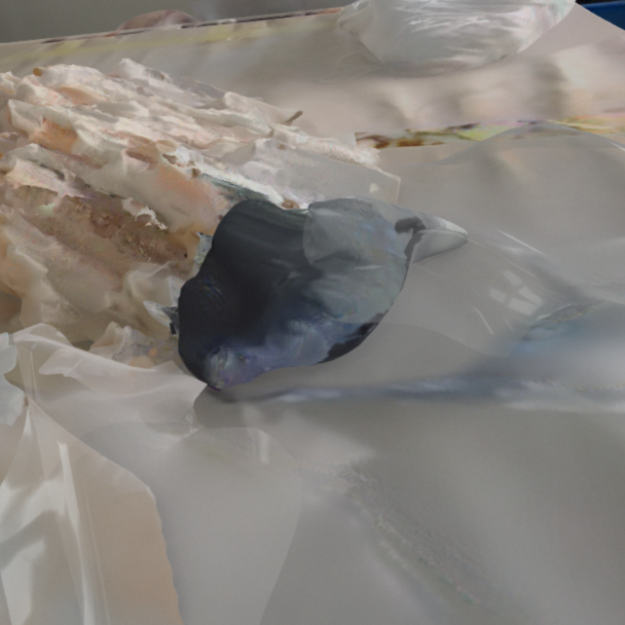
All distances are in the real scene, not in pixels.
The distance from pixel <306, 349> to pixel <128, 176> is 21.4 cm.
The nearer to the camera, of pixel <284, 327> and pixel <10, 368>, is pixel <10, 368>.
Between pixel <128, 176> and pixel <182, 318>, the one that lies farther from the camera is pixel <128, 176>.
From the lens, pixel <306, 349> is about 34.5 cm away.
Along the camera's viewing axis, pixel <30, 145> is 41.9 cm out.
